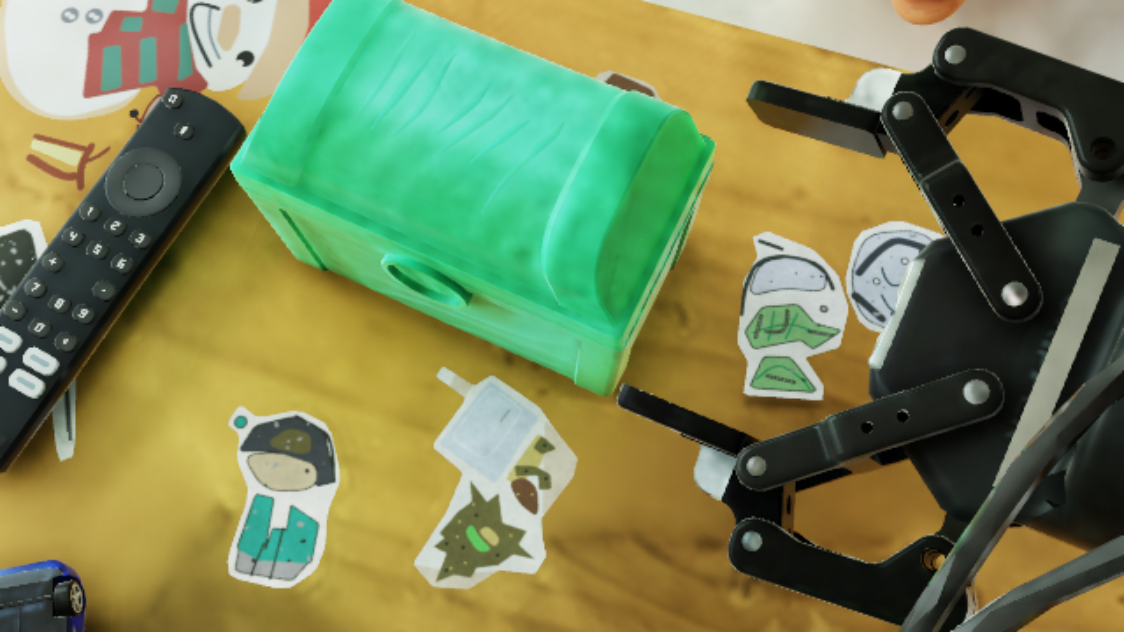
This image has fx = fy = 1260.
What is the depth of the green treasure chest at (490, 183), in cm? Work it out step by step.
True size: about 13.3 cm
Endpoints: (275, 87), (674, 266)
Apparent size = sqrt((674 - 275)^2 + (266 - 87)^2) = 437 px
Depth = focal length * true size / apparent size = 1260 * 13.3 / 437 = 38.3 cm
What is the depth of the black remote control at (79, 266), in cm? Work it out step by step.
True size: about 3.7 cm
Endpoints: (49, 244), (128, 301)
Apparent size = sqrt((128 - 49)^2 + (301 - 244)^2) = 97 px
Depth = focal length * true size / apparent size = 1260 * 3.7 / 97 = 48.1 cm
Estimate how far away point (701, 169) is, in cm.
39.8
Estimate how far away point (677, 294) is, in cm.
46.0
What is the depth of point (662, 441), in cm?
43.9
